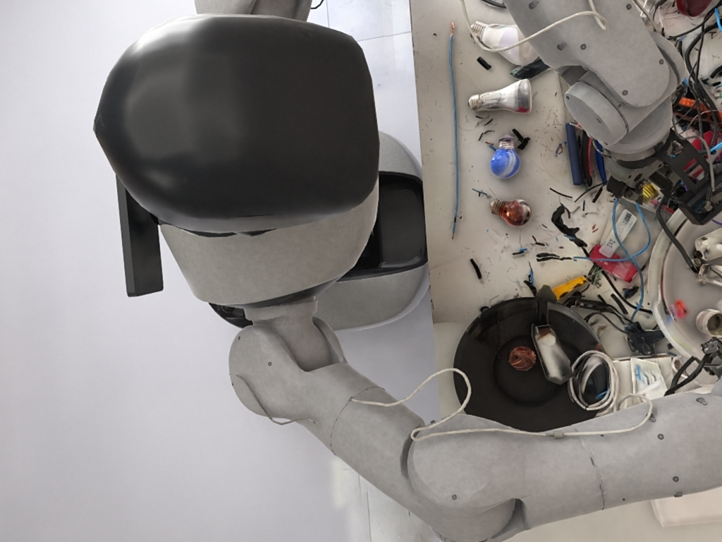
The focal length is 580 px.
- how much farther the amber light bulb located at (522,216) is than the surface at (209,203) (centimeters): 54.6
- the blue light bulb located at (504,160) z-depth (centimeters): 94.6
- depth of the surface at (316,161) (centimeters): 40.8
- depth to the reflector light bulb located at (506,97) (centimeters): 94.8
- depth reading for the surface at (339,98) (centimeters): 41.8
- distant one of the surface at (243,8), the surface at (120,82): surface at (243,8)
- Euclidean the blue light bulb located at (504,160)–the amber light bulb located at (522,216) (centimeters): 9.5
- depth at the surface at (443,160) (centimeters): 101.0
